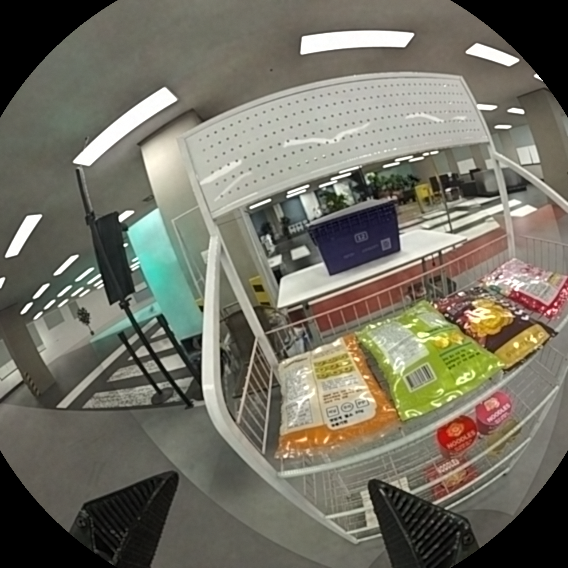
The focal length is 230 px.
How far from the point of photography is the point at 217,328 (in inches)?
10.23

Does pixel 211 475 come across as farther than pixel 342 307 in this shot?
Yes

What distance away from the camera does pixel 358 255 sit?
1.261m

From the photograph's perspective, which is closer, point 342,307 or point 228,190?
point 228,190

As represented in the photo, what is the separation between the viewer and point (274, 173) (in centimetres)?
35.9

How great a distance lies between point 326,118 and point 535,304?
50.8 cm

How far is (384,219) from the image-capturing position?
3.882 ft

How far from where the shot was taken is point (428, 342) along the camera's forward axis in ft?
0.897

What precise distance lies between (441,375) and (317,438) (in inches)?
6.97

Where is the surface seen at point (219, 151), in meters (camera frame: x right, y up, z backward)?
(-0.115, 0.238, -0.348)

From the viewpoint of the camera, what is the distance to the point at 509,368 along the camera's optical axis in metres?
0.181

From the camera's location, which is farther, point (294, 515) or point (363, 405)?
point (294, 515)

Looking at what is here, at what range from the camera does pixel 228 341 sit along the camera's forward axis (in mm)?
1753

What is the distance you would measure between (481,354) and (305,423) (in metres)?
0.259

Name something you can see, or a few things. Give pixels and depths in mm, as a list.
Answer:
- green snack bag (409,357): 272 mm
- pink snack bag (517,288): 271 mm
- white wire rack (265,187): 365 mm
- red container (458,430): 297 mm
- purple tote (338,237): 1230 mm

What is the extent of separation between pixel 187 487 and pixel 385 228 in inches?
78.45

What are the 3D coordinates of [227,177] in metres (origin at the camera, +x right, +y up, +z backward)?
(-0.099, 0.187, -0.361)

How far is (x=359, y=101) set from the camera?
0.315 meters
